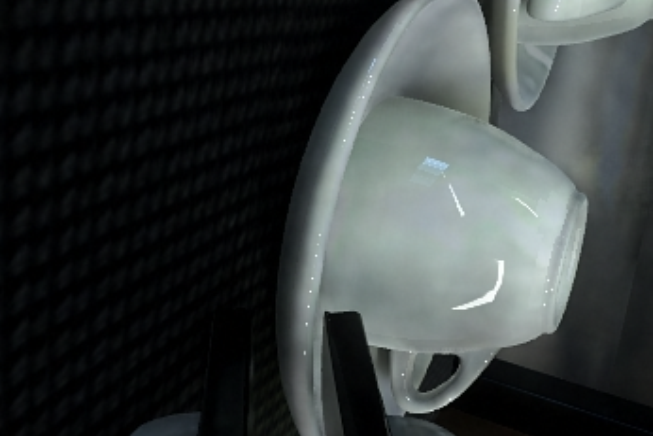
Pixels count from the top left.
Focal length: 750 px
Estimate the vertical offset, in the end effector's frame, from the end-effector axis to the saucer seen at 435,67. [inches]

The gripper should go 1.3 inches up.

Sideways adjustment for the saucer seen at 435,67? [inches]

Best guess: 1.6 inches to the right.

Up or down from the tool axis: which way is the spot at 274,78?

Move up.

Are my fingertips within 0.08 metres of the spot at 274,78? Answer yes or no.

yes

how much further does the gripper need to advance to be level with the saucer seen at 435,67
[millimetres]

About 77 millimetres along the axis.

